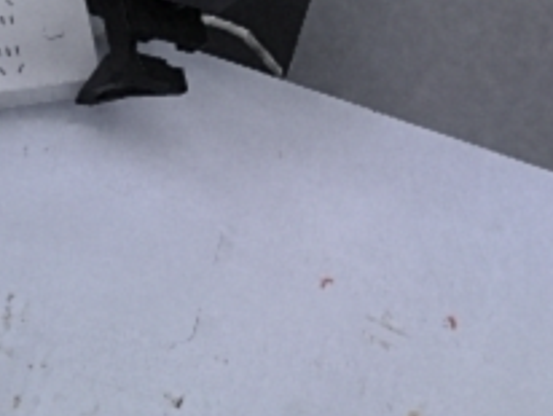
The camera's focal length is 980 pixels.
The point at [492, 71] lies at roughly 1.67m from the camera.
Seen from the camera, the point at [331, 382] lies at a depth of 0.69m.
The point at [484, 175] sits 0.77m from the camera.
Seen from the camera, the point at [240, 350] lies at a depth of 0.68m.
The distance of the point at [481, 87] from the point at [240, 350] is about 1.08m.
